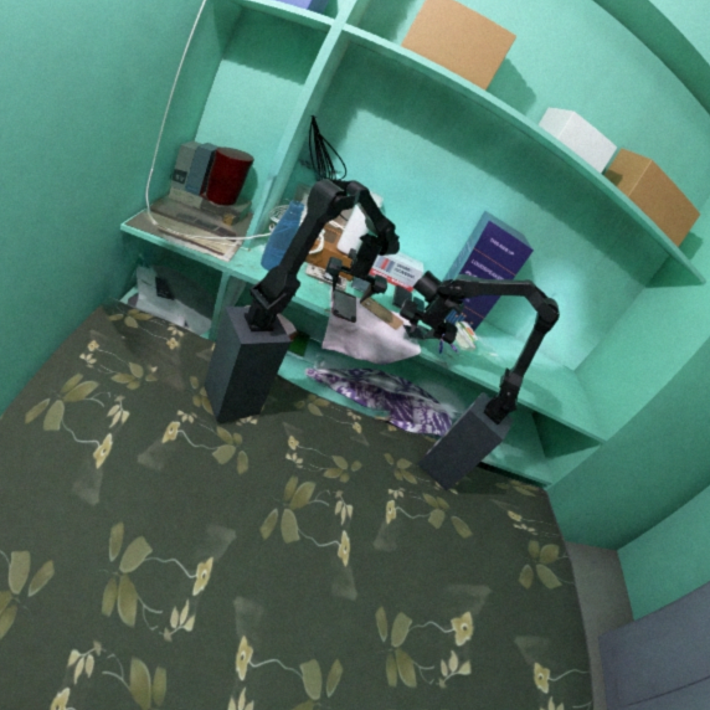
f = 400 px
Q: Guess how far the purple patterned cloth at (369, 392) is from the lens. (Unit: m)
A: 1.47 m
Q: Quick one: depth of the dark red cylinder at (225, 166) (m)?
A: 1.21 m
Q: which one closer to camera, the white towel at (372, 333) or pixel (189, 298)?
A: the white towel at (372, 333)
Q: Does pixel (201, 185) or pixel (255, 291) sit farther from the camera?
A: pixel (201, 185)
